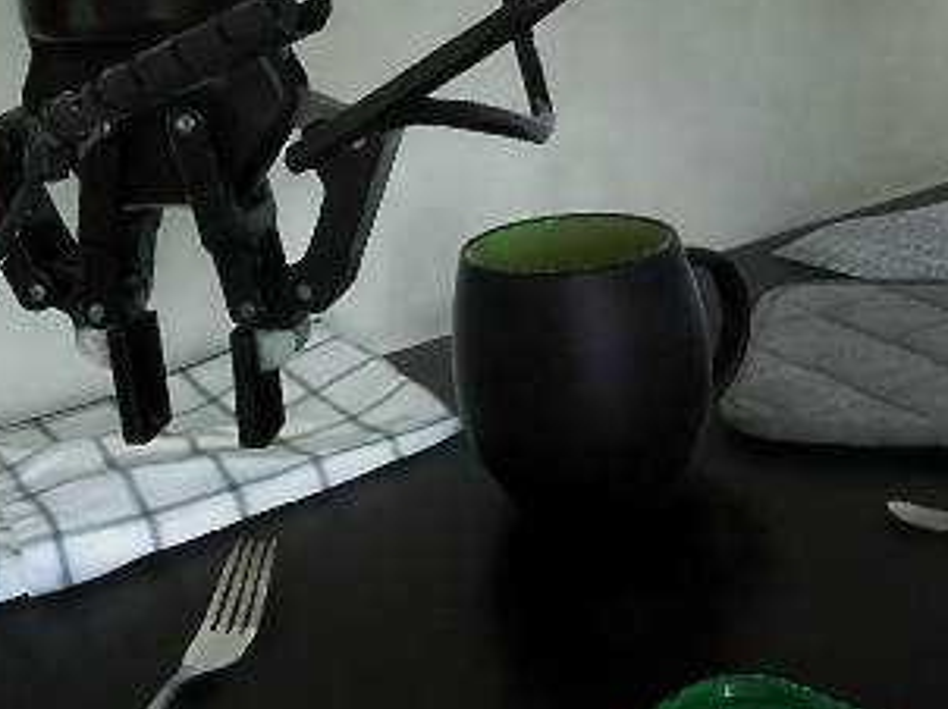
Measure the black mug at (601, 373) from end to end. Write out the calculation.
Physical size ~ 13.2 cm
Edge pixels: (601, 213), (601, 523)
Apparent size = 523 - 213 = 310 px
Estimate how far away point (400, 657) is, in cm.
43.7
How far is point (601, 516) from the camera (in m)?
0.501
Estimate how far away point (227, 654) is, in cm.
44.8
